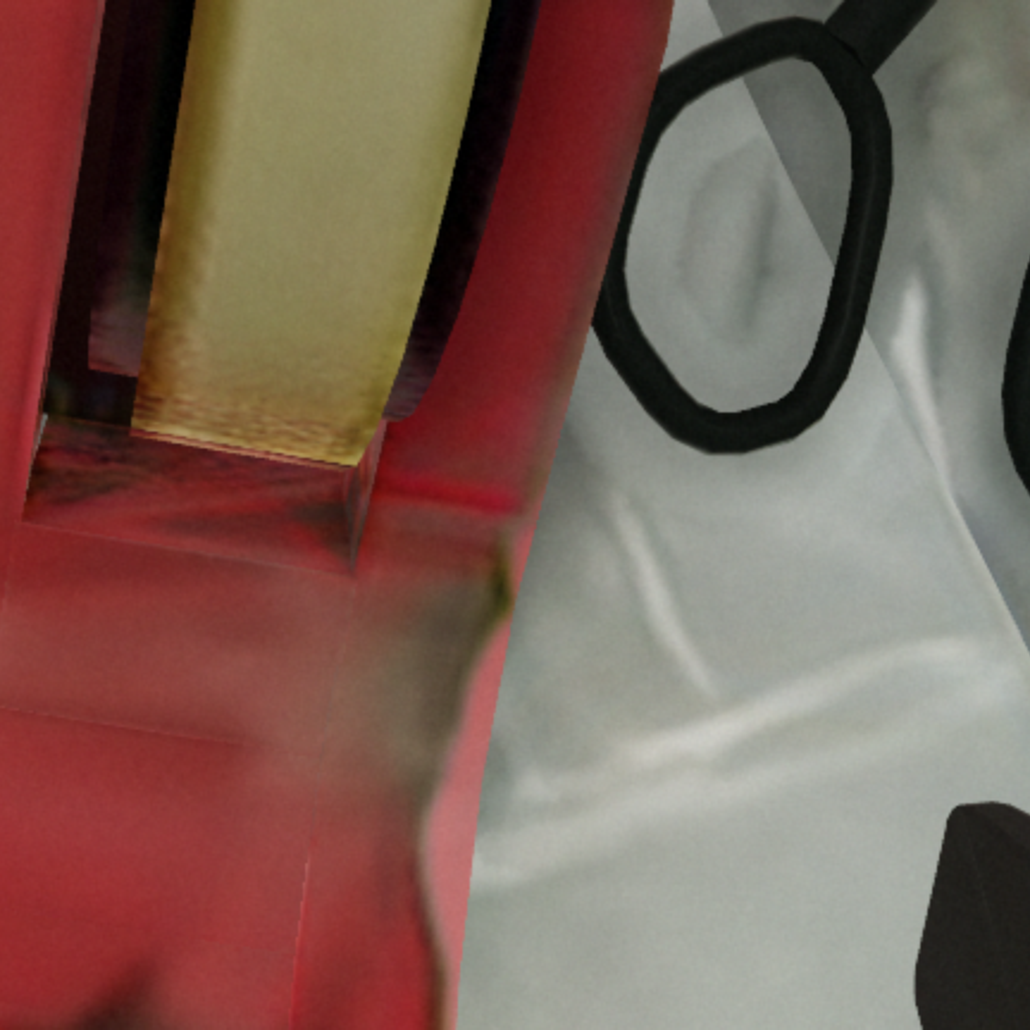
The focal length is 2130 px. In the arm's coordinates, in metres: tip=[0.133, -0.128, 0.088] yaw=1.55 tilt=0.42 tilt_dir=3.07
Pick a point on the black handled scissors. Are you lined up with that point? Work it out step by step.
Black handled scissors: pixel (883, 25)
Where the gripper would land: (108, 658)
Gap right in the picture ≈ 0.086 m
Gap up in the picture ≈ 0.058 m
Picture right, in the arm's axes = (cos(yaw), sin(yaw)) = (cos(1.55), sin(1.55)) = (0.021, 1.000)
Picture up, in the arm's axes = (-sin(yaw), cos(yaw)) = (-1.000, 0.021)
Move = gap right * picture right + gap up * picture up = 0.086 * (0.021, 1.000) + 0.058 * (-1.000, 0.021) = (-0.056, 0.087) m
Target = tip + move = (0.133, -0.128) + (-0.056, 0.087) = (0.077, -0.041) m
Distance to move = sqrt((-0.056)^2 + 0.087^2) = 0.103 m
Lined up (within 0.02 m)? 0.103 >= 0.02, so no
